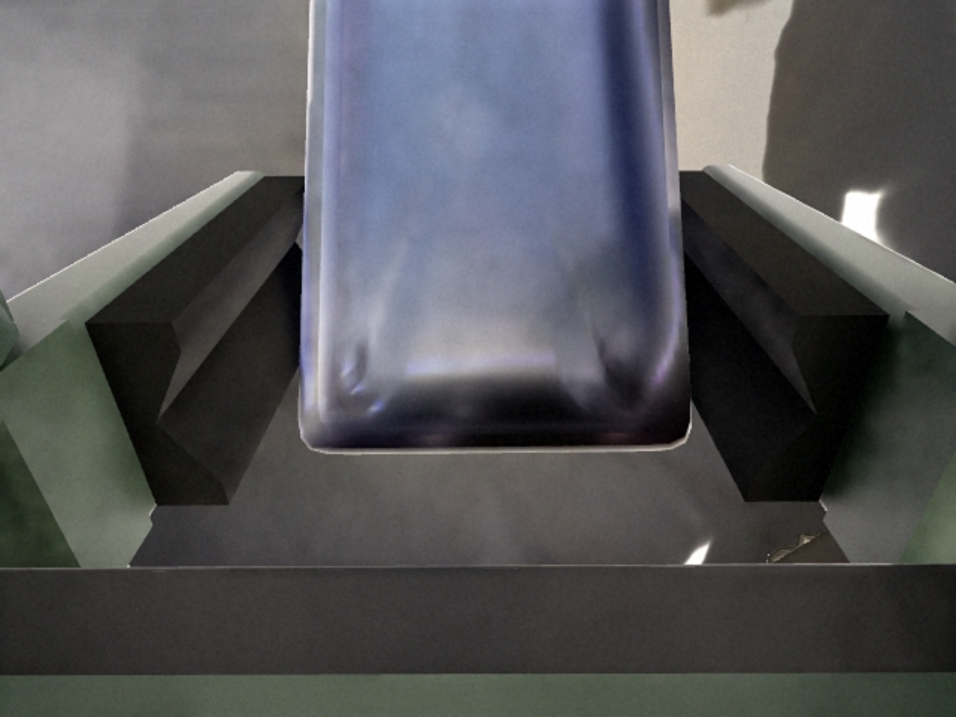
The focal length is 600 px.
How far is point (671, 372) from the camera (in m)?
0.077
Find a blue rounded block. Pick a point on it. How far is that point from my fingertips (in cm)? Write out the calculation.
Where the fingertips would meet: at (483, 230), depth ≈ 10.2 cm
Blue rounded block: at (420, 292), depth ≈ 8.7 cm
Forward = object depth − fingertip depth = 8.7 − 10.2 = -1.5 cm
Right of the fingertips ≈ -0.9 cm
Down from the fingertips ≈ 1.2 cm
Total distance = √(forward² + right² + down²) = √((-1.5)² + (-0.9)² + 1.2²) = 2.1 cm
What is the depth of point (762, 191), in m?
0.078
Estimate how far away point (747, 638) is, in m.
0.024
